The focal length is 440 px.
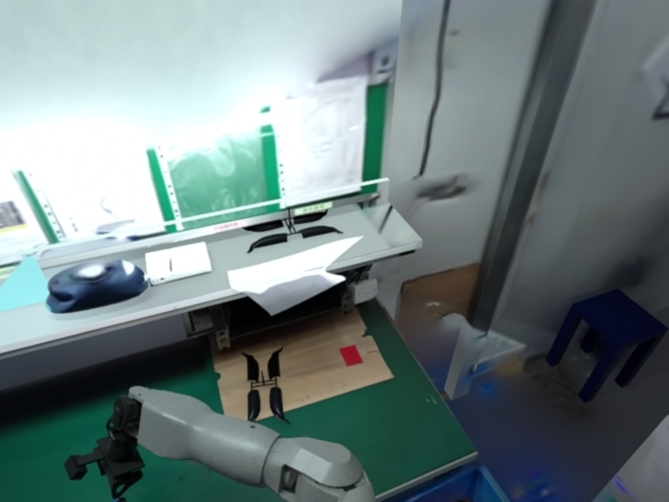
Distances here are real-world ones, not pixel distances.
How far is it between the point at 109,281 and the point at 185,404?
0.986 feet

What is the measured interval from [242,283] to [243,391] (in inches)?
15.76

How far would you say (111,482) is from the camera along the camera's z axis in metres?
0.909

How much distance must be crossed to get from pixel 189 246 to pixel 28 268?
34.5 cm

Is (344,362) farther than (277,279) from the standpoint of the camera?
Yes

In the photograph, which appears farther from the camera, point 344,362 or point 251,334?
point 251,334

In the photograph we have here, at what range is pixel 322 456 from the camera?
777mm

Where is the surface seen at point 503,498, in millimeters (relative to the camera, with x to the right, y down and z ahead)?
(420, 617, 1100)

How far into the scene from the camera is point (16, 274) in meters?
0.988

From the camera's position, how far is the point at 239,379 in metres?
1.292

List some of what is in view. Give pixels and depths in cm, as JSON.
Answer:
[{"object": "attached moulding", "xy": [277, 410], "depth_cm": 119.9}, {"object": "paper sheet", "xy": [283, 282], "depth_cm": 105.0}]

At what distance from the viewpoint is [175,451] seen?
2.760 feet

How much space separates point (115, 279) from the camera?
0.932 metres

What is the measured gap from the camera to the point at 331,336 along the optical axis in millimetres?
1417

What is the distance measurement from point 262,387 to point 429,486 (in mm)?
514

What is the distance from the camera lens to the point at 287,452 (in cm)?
79.3

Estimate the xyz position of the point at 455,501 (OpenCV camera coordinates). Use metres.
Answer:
(0.338, 0.702, 1.238)
